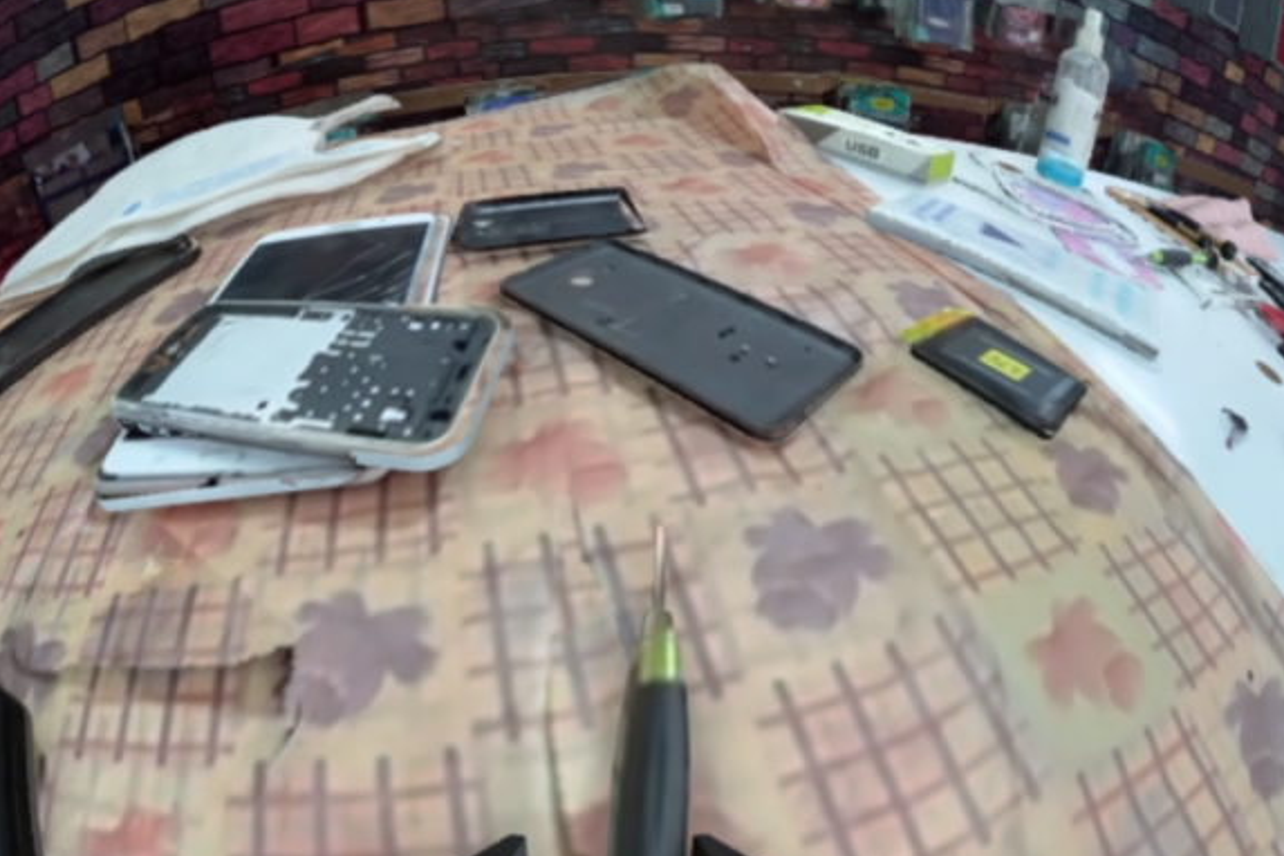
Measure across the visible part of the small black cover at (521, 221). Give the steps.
Real size ≈ 9.0 cm
Endpoints: (452, 229), (636, 209)
Apparent size = √((636 - 452)² + (229 - 209)²) = 185 px
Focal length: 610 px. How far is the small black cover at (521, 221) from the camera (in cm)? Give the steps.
Distance = focal length · real size / apparent size = 610 · 9.0 / 185 = 29.7 cm
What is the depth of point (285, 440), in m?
0.152
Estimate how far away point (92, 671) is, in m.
0.111
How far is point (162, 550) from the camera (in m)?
0.141
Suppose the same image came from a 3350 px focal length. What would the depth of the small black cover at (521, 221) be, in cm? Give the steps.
Distance = focal length · real size / apparent size = 3350 · 9.0 / 185 = 163.0 cm
